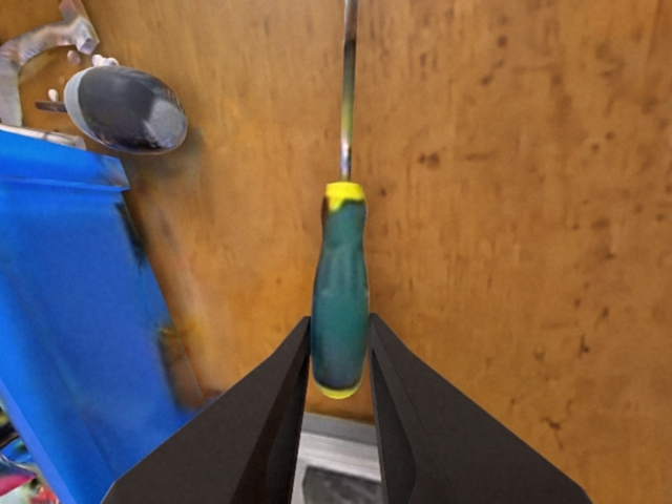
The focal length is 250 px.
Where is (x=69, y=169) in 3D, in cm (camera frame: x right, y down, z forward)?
(-13.5, -4.2, 12.8)

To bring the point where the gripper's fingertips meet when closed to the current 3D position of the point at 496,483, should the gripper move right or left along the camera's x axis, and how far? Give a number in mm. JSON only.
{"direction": "right", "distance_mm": 21}

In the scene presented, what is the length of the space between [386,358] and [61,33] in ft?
0.753

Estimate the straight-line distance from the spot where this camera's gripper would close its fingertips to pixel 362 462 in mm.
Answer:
94

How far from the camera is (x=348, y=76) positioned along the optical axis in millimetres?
89

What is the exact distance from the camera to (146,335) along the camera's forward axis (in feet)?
0.528

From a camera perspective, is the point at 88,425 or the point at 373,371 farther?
the point at 88,425

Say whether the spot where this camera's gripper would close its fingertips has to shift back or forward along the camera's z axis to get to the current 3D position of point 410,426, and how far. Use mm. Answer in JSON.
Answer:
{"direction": "back", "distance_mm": 58}

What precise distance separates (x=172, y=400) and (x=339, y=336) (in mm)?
148

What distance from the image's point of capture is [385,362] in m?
0.074

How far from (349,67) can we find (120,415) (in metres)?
0.201

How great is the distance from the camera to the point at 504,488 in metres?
0.035

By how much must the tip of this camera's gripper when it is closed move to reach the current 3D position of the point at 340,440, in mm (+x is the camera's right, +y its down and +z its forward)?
(1, 82, 43)

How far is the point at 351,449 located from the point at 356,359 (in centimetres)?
8.7

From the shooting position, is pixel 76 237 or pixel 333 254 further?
pixel 76 237

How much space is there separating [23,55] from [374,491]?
320 millimetres

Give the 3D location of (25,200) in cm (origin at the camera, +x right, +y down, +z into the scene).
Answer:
(-14.1, -2.4, 11.6)

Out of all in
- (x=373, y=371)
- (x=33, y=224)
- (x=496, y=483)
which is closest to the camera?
(x=496, y=483)

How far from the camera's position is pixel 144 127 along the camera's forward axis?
4.45 inches

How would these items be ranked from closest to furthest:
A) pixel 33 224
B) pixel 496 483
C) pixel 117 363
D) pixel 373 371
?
pixel 496 483 < pixel 373 371 < pixel 33 224 < pixel 117 363

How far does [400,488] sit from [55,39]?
261mm

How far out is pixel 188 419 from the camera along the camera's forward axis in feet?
0.590

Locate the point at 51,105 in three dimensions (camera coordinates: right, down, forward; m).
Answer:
(-0.157, -0.081, 0.140)

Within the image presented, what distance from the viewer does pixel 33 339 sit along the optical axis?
10.2 centimetres

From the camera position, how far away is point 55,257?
0.122 m

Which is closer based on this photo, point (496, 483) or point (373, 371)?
point (496, 483)

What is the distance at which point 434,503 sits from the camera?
0.041m
